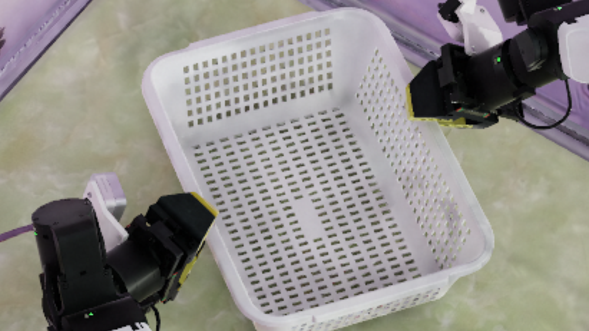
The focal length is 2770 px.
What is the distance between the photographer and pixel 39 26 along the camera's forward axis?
2976mm

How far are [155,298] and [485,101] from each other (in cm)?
38.2

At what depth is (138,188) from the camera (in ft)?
9.35

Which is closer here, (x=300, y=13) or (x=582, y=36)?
(x=582, y=36)

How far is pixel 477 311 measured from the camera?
2790 millimetres

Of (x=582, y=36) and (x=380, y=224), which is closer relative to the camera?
(x=582, y=36)

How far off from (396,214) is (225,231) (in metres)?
0.18

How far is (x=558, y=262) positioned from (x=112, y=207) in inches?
19.15

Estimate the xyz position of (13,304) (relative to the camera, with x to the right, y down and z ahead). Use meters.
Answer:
(-0.280, 0.139, 2.759)

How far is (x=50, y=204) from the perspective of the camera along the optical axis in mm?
2556

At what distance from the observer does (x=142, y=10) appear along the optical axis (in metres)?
2.99

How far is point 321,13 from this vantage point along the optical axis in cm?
286.1

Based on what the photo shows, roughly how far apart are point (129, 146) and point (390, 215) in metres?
0.28

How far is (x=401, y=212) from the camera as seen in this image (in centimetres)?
284.1

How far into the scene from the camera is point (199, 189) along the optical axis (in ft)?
8.93

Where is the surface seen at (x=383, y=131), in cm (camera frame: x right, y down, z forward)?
(9.2, -3.5, 287.0)
